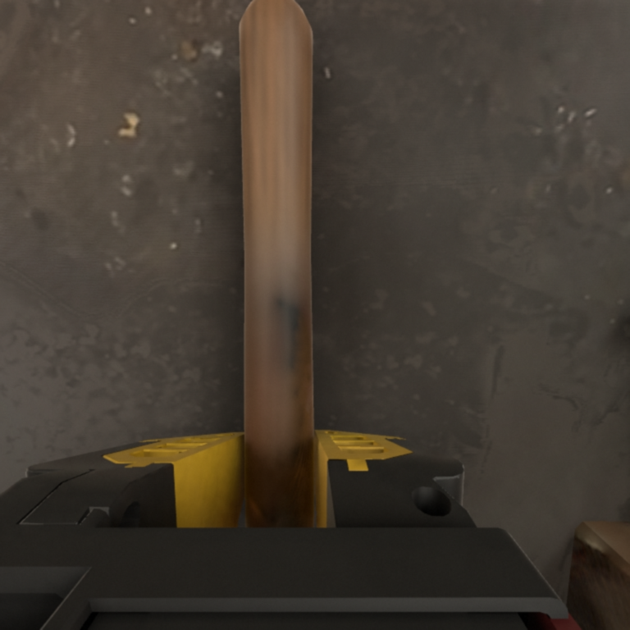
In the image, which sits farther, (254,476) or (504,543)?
(254,476)

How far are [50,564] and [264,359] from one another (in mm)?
61

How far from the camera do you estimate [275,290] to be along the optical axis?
88 mm

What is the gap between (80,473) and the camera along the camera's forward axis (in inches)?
1.95

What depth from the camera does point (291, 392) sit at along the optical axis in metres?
0.091

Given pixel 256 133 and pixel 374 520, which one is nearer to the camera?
pixel 374 520

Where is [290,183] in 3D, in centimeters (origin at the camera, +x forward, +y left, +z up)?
(8.7, 0.7, 3.7)

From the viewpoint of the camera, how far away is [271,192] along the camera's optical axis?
0.282 feet

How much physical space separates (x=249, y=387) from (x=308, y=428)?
2.3cm

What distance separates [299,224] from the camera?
9.0 centimetres

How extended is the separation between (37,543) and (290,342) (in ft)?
0.207

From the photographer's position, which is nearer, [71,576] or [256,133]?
[71,576]

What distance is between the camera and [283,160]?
86mm

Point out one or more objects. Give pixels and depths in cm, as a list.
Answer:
- wooden handled hammer (276, 93): 8.4 cm

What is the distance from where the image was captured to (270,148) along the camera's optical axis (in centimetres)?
8.5

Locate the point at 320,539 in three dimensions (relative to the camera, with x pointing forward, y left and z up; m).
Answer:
(0.035, -0.001, -0.026)

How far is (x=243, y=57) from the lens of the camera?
0.285 ft
